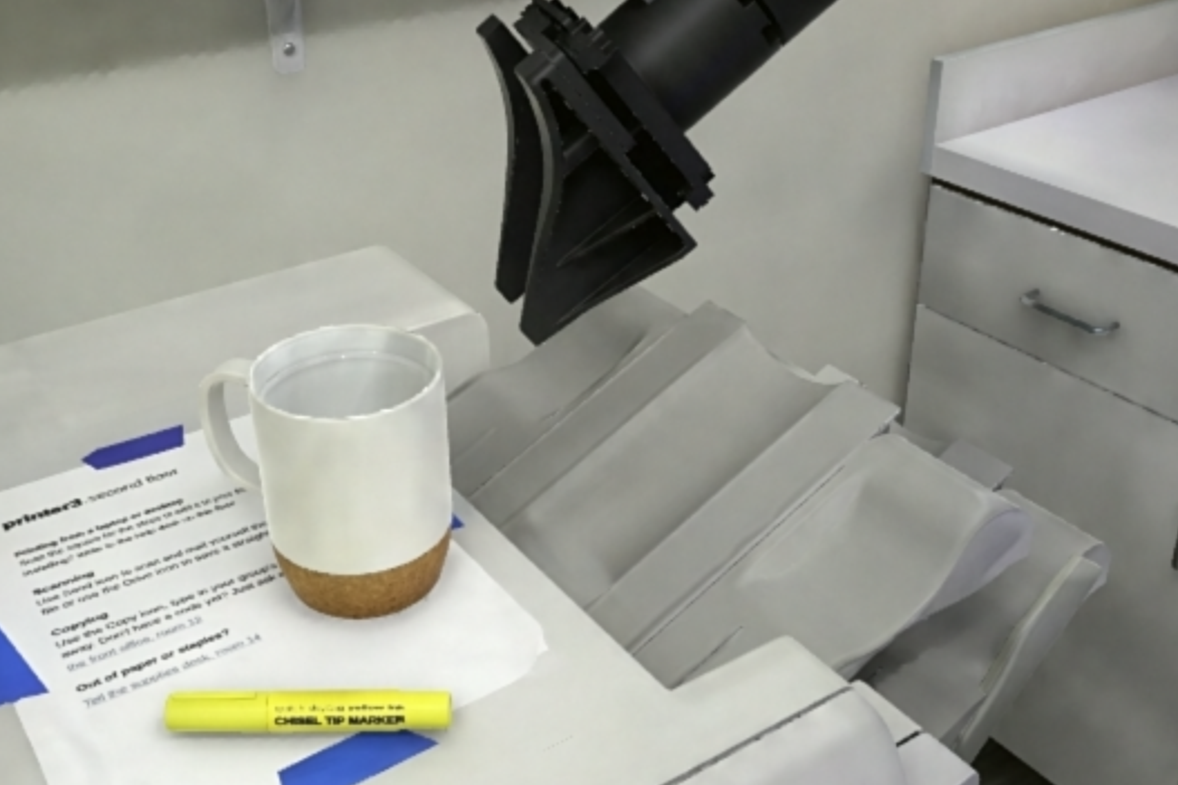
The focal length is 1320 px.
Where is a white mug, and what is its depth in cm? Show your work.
Pixel: (383, 401)
Opposite edges: (318, 329), (335, 616)
Size in the image = √((335 − 318)² + (616 − 329)²) = 288 px
Physical size ≈ 13.4 cm
Depth = focal length × physical size / size in the image = 1320 × 13.4 / 288 = 61.4 cm
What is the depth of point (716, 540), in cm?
73.1
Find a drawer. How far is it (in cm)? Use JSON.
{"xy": [1123, 303], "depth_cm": 140.6}
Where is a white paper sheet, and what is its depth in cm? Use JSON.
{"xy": [68, 584], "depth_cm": 64.6}
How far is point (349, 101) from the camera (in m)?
1.164
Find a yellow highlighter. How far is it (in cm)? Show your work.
Pixel: (392, 705)
Opposite edges: (266, 710), (450, 710)
Size in the image = 450 − 266 = 184 px
Physical size ≈ 7.6 cm
Depth = focal length × physical size / size in the image = 1320 × 7.6 / 184 = 54.5 cm
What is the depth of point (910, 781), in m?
0.589
